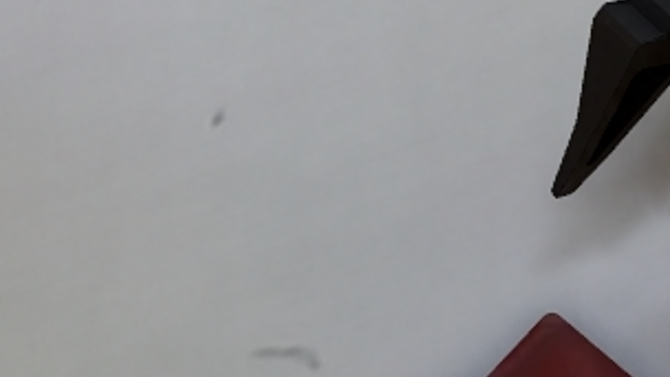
the spot at (574,31) camera distance (feet):
4.3
depth of the spot at (618,184) (feet):
4.3
estimated depth of the spot at (508,212) (feet):
4.3
dist the spot at (49,25) to the spot at (508,212) (feet):
0.6
the spot at (618,184)–the spot at (329,289) distance (feet):
0.4
camera-to-spot at (254,87) distance (feet):
4.4
the spot at (49,25) depth value (feet):
4.4
